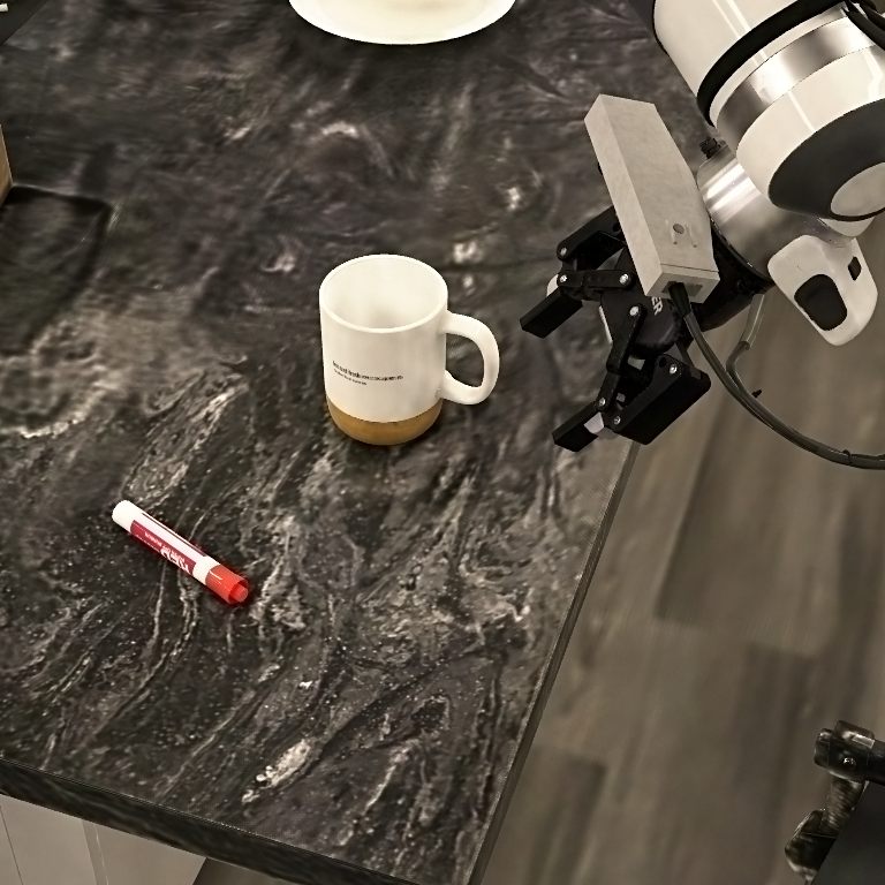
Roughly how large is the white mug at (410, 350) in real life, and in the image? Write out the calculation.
True size ≈ 12.9 cm
Edge pixels: (404, 256), (416, 436)
Size in the image = √((416 - 404)² + (436 - 256)²) = 180 px
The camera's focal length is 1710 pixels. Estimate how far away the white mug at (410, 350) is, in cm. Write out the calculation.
Depth = focal length · true size / size in the image = 1710 · 12.9 / 180 = 122.5 cm
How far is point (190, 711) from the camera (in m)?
1.06
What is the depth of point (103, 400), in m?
1.27
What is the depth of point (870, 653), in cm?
236.3
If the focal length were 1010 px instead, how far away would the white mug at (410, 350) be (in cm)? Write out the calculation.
Depth = focal length · true size / size in the image = 1010 · 12.9 / 180 = 72.4 cm
